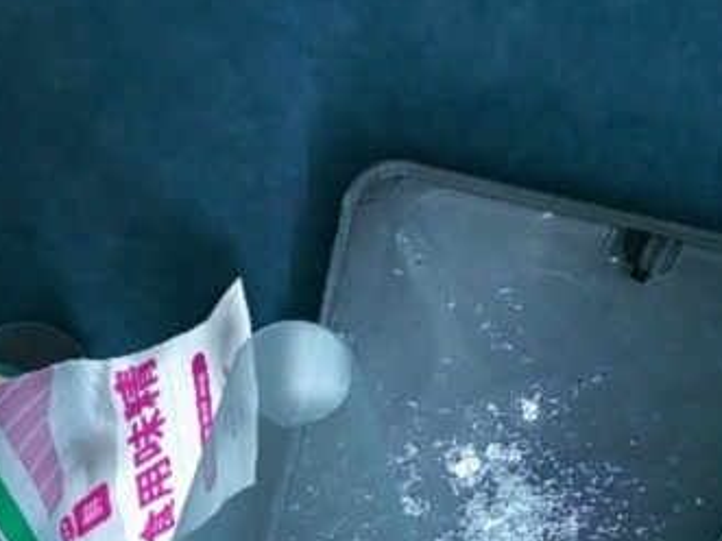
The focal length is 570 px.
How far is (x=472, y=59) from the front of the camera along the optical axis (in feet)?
0.833

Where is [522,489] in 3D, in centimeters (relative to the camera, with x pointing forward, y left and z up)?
(32.1, -8.9, -12.5)

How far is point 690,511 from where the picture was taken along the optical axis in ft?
1.100

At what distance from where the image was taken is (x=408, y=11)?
24.6 centimetres

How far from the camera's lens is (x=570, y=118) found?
266mm

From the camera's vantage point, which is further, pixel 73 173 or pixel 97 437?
pixel 73 173

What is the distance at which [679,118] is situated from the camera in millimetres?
271

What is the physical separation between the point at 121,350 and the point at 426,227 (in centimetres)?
16.1

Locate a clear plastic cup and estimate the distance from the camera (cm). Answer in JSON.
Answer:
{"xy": [289, 500], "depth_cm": 9.2}

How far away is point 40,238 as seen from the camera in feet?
0.836

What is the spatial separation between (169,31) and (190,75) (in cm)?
1.8

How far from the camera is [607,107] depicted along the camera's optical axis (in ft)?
0.873

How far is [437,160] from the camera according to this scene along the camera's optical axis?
265 millimetres

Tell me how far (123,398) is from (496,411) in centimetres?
19.4

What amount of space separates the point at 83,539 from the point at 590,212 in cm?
22.3

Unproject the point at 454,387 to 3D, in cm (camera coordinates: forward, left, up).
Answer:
(29.6, -4.7, -6.2)

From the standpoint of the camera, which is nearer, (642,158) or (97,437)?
(97,437)
